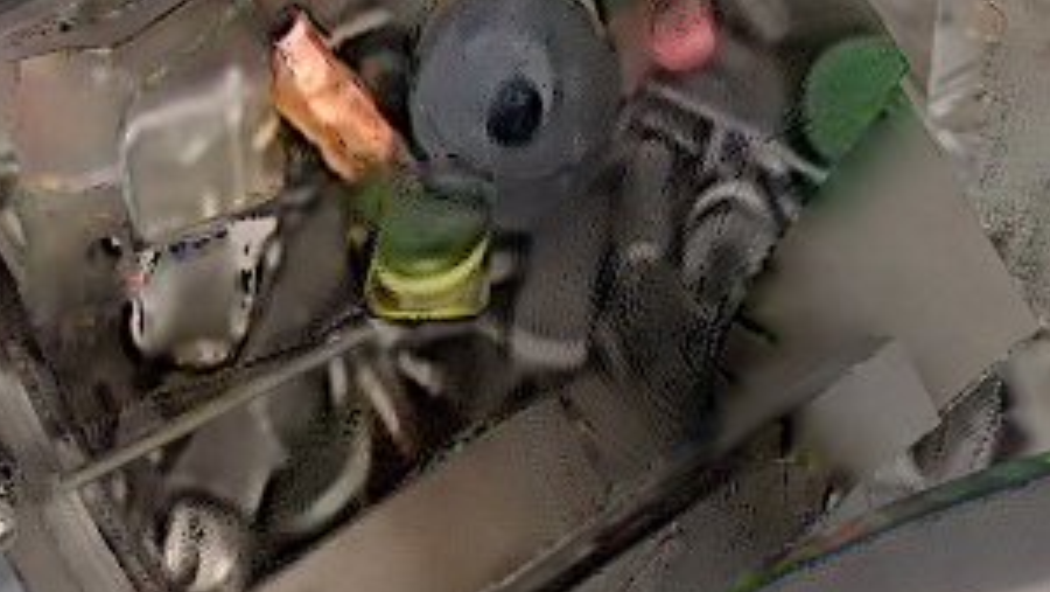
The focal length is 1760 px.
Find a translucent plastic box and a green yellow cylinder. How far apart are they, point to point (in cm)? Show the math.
Translucent plastic box: pixel (218, 96), depth ~ 57.2 cm
Green yellow cylinder: pixel (453, 264), depth ~ 54.8 cm
Offset across the image ~ 9.2 cm
Depth offset = 57.2 - 54.8 = 2.4 cm
Distance = sqrt(offset across the image**2 + depth offset**2) = sqrt(9.2**2 + 2.4**2) = 9.5 cm
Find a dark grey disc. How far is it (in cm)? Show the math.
Pixel: (509, 61)
Opposite edges: (417, 77), (619, 77)
Span in pixels = 619 - 417 = 202 px
Real span ~ 6.9 cm
Depth = focal length * real span / span in pixels = 1760 * 6.9 / 202 = 60.1 cm
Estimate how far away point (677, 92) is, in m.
0.633
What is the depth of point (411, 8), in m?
0.644
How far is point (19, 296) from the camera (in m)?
0.575
